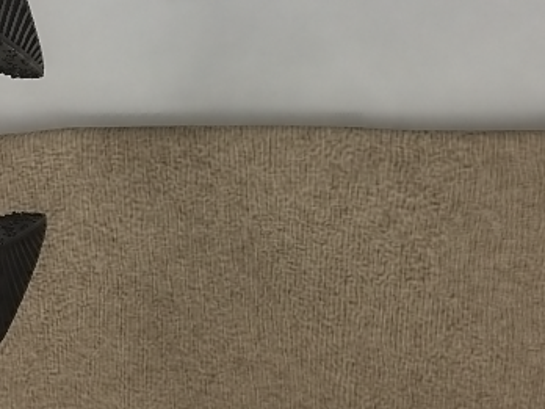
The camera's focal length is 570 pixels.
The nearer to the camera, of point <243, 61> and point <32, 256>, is point <32, 256>.
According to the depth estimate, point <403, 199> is 9.0 inches from the camera.
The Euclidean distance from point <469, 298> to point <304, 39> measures 4.9 inches.
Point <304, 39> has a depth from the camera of 9.1 inches.
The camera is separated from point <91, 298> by 9.8 inches.
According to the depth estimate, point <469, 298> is 9.4 inches from the camera.
